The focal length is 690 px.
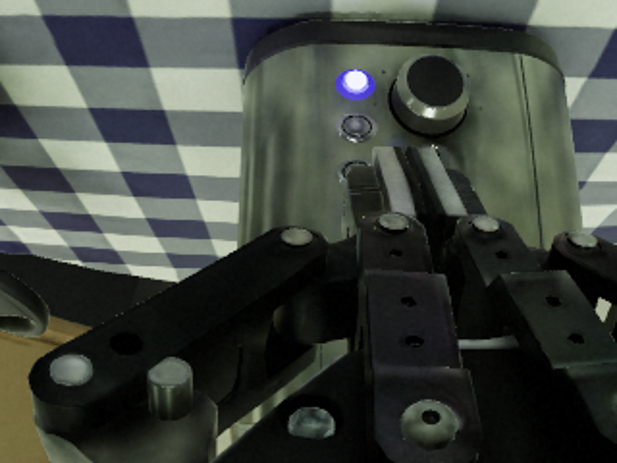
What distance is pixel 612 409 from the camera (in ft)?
0.246

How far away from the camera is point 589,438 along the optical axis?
2.95 inches

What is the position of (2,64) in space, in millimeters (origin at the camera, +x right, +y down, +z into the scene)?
(-155, -81, 319)

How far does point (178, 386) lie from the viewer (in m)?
0.087

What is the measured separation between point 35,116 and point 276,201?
19.0 cm

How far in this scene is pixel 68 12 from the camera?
0.280 meters

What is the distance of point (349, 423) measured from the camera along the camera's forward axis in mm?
84

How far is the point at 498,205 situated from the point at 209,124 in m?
0.182

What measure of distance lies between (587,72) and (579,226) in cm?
9.9

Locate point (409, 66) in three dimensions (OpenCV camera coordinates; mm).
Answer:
(38, -60, 249)

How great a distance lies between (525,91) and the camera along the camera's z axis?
0.869ft

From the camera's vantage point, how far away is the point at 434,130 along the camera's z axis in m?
0.253

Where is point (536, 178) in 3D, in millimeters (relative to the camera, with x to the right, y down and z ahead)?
(87, -18, 254)

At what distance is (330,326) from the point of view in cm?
12.2

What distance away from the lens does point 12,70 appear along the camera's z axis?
0.324 metres
